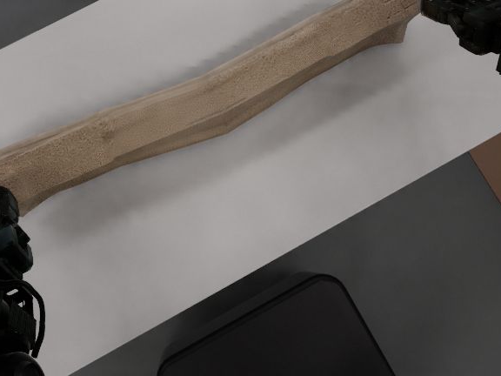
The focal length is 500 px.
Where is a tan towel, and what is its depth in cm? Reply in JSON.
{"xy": [245, 85], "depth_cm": 84.5}
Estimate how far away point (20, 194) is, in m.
0.809
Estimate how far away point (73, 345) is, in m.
0.883
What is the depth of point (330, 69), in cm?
95.8
